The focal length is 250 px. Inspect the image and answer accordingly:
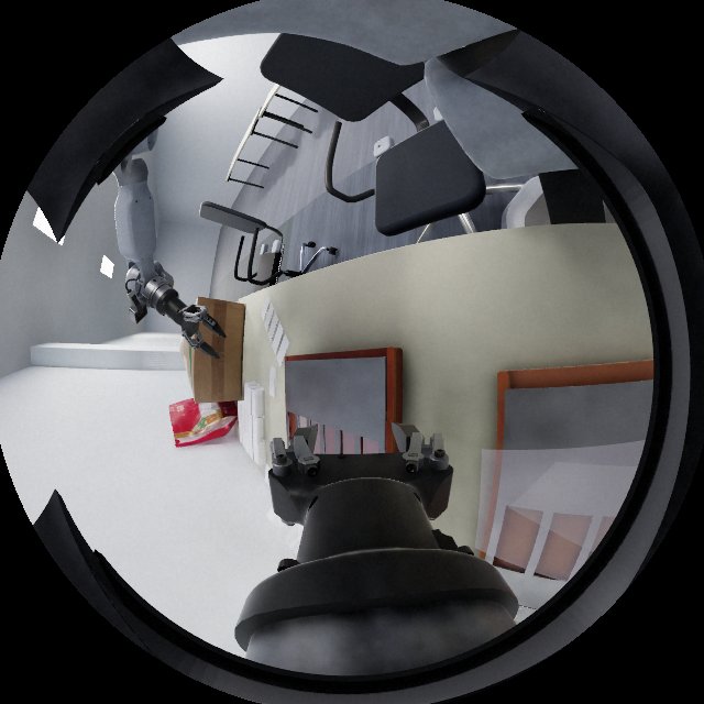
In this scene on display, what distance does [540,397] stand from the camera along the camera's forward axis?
15.3 centimetres

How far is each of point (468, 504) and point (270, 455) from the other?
58.6 cm

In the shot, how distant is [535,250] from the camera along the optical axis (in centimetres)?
16.8

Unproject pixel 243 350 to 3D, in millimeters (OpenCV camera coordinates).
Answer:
(-406, -6, 880)

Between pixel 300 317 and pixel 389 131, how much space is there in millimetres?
1737

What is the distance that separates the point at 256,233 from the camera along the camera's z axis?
134.7cm

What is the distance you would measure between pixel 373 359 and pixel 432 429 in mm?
111

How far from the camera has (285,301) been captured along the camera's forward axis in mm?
573

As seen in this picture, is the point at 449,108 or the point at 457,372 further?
the point at 457,372

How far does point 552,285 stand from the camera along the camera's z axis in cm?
15.8

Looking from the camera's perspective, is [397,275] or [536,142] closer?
[536,142]

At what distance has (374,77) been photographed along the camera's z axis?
0.467 meters

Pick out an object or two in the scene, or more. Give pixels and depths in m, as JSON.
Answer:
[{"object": "slotted board", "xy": [340, 402], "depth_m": 0.357}]

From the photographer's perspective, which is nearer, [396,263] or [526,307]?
[526,307]

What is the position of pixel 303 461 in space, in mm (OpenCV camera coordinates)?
(-24, 53, 111)

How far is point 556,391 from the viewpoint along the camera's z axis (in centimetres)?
14.3

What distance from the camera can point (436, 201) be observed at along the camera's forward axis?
57.8cm

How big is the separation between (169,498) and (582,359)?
2.818 ft
